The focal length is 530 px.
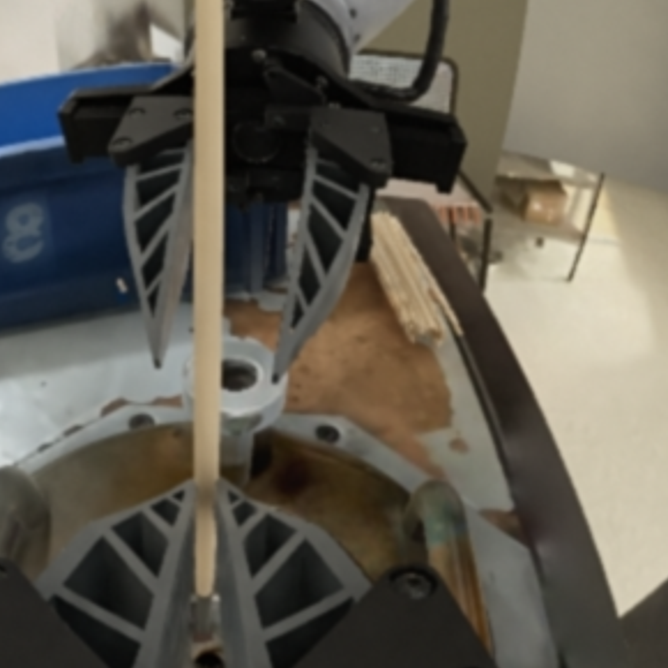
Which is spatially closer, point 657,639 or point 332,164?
point 332,164

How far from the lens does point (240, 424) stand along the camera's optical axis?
0.174 metres

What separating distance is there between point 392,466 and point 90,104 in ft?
0.756

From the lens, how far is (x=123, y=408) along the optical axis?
0.282 meters

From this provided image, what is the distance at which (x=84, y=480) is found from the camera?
20.2 cm

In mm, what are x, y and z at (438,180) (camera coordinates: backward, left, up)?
(-181, -39, 53)

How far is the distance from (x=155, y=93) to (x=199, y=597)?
16.3cm

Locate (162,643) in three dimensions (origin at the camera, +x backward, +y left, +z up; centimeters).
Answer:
(-5.0, 1.7, -3.5)

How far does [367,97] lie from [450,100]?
1.694 metres

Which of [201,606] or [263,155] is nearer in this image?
[201,606]

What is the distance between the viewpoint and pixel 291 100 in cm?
15.4

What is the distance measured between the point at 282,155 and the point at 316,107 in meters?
0.024

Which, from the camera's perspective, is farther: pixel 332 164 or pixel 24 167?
pixel 24 167

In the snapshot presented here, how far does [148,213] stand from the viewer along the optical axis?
129 millimetres

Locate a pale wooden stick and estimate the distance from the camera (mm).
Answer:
(213, 44), 60 mm

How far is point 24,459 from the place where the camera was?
239mm

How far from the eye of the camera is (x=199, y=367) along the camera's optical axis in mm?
89

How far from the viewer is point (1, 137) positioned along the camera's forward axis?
46.0cm
